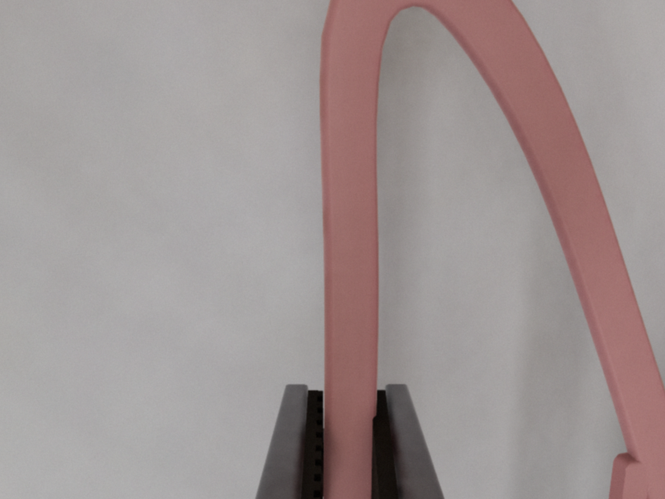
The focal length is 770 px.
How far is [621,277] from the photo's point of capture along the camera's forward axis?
14.9cm

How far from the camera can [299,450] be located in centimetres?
13.2

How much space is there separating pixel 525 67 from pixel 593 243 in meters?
0.037

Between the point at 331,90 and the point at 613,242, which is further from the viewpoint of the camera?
the point at 613,242

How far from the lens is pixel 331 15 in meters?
0.119

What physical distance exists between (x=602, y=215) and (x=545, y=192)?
0.013 metres

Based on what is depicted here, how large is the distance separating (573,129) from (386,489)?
0.070 m

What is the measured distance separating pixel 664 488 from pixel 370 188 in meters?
0.101

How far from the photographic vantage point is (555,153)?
0.448 ft

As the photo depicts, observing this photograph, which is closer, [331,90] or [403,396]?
[331,90]

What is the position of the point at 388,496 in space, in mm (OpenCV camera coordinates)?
(9, 39, 121)

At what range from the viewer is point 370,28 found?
121 mm

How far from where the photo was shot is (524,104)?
13.2 cm

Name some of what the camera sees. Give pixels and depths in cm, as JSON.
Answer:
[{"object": "pink hanger", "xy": [348, 444], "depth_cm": 14.4}]

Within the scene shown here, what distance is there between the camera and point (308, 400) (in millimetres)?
149

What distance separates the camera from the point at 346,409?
141 millimetres

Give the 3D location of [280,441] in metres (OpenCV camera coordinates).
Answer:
(-0.009, 0.034, 0.134)
